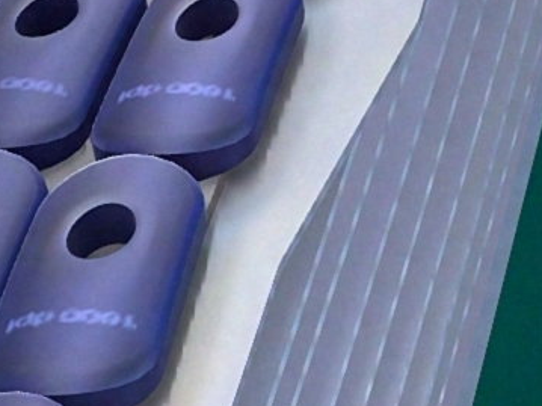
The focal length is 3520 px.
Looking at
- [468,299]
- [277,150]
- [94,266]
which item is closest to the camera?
[94,266]

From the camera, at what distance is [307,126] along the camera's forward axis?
1.631ft

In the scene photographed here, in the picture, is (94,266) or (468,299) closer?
(94,266)

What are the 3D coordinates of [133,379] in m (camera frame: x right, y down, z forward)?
(-0.017, 0.022, 0.435)

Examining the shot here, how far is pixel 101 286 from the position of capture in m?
0.449

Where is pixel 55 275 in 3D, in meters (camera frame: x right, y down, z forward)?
(-0.028, 0.009, 0.453)

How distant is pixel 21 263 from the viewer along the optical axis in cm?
46.0

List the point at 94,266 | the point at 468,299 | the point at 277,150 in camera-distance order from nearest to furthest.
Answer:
the point at 94,266 < the point at 277,150 < the point at 468,299

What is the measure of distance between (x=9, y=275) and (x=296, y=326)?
4.2cm

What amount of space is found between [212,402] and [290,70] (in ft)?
0.274

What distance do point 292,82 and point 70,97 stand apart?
0.111ft

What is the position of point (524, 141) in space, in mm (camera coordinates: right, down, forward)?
(48, -12, 670)

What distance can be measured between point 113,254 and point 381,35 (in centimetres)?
7.8

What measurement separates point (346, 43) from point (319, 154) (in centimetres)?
3.2

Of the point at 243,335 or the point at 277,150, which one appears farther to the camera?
the point at 277,150

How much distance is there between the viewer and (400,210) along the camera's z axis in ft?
1.853

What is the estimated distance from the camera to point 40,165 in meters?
0.489

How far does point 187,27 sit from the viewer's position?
0.513 metres

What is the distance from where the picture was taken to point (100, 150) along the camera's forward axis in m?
0.485

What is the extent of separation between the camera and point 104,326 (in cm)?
44.2

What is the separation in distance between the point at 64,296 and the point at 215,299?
0.077 feet

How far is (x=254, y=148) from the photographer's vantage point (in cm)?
48.7
